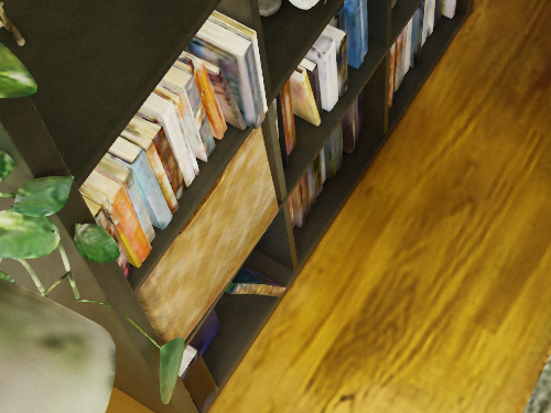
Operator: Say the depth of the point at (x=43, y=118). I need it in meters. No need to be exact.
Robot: 1.3
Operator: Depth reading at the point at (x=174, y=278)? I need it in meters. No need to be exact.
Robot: 1.7
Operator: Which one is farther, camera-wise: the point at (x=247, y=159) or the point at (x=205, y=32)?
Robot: point at (x=247, y=159)
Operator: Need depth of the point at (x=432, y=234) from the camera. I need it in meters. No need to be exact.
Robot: 2.4
